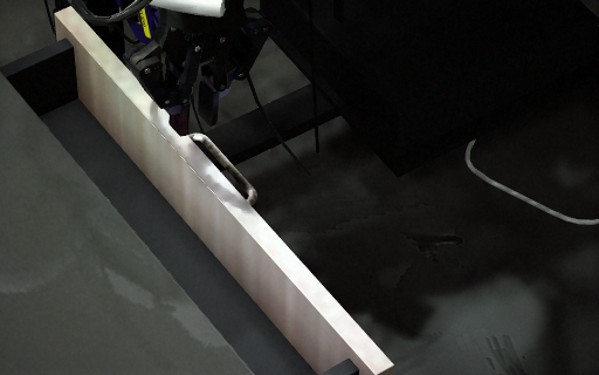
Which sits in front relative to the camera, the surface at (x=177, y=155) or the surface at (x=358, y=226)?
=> Looks like the surface at (x=177, y=155).
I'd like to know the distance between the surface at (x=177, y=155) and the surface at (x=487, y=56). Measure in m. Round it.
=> They're about 1.1 metres apart.
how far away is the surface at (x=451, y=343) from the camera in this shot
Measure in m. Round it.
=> Estimated at 2.7 metres.
